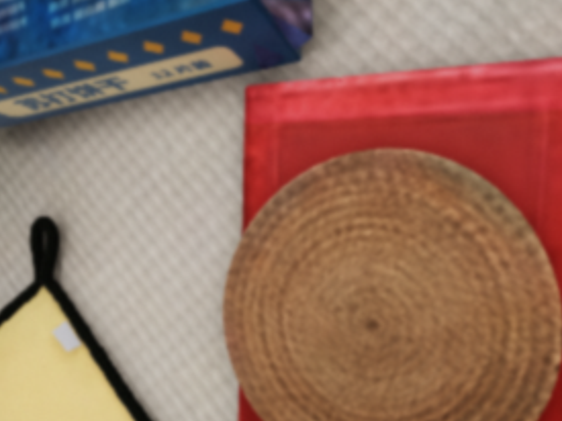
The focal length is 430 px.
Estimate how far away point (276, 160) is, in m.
0.216
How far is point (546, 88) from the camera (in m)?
0.177
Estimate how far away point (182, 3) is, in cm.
17.4
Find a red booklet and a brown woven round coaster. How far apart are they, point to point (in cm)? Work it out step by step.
Red booklet: at (518, 135), depth ≈ 18.1 cm
Brown woven round coaster: at (385, 248), depth ≈ 19.6 cm
Offset in the image plane ≈ 7.1 cm
Depth offset = 19.6 − 18.1 = 1.5 cm
Distance = √(offset in the image plane² + depth offset²) = √(7.1² + 1.5²) = 7.3 cm
